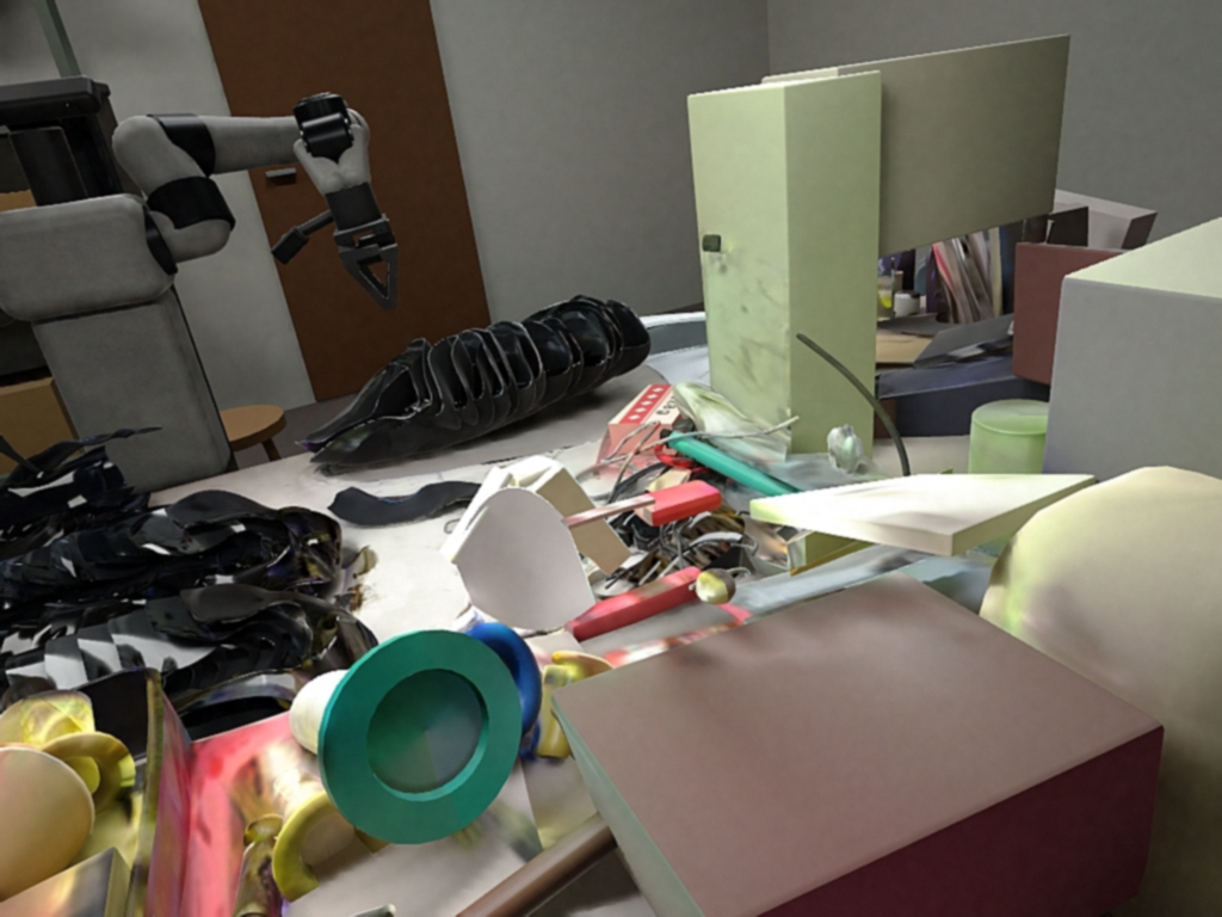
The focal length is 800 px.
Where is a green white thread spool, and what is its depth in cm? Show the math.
Location: (448, 758)
Edge pixels: (323, 787), (516, 686)
Span in the image = √((516 − 323)² + (787 − 686)²) = 218 px
Actual span ≈ 9.5 cm
Distance from the camera = focal length × actual span ÷ span in the image = 800 × 9.5 ÷ 218 = 34.9 cm
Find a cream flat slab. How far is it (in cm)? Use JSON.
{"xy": [929, 527], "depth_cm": 38.2}
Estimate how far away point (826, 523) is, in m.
0.438
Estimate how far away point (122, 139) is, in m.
1.056
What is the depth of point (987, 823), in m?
0.264
